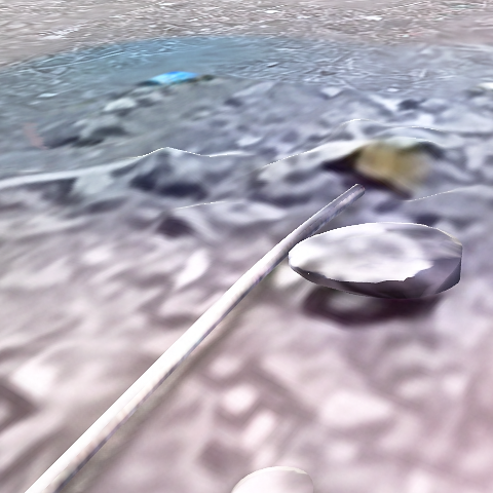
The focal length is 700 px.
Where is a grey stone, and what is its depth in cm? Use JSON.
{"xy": [410, 260], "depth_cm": 21.9}
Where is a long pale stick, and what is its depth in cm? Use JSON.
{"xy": [139, 394], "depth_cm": 19.5}
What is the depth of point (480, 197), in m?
0.318
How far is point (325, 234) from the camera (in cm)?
23.6
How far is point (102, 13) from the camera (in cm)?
71.8
